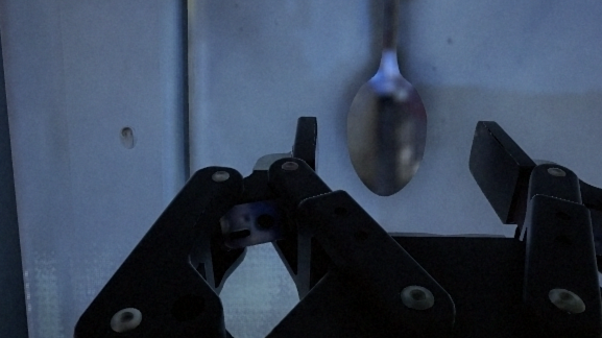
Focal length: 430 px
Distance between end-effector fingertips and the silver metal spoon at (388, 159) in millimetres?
25 mm

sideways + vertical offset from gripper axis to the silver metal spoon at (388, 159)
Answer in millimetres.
right 2 mm / down 20 mm

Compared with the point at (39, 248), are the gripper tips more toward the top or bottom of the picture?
top

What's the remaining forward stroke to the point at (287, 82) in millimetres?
39 mm

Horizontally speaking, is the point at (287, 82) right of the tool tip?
no

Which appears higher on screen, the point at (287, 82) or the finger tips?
the point at (287, 82)

